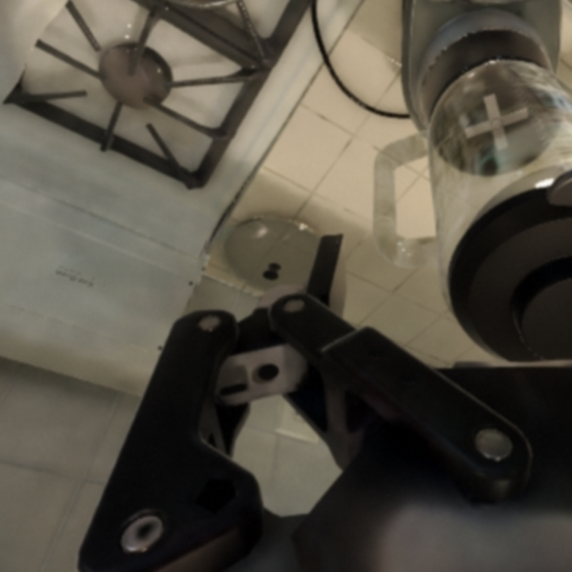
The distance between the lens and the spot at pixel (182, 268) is 0.66 m.
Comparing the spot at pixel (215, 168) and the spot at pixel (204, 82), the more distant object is the spot at pixel (215, 168).
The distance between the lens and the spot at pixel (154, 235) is 0.74 m.
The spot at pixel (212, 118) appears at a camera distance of 0.67 m.
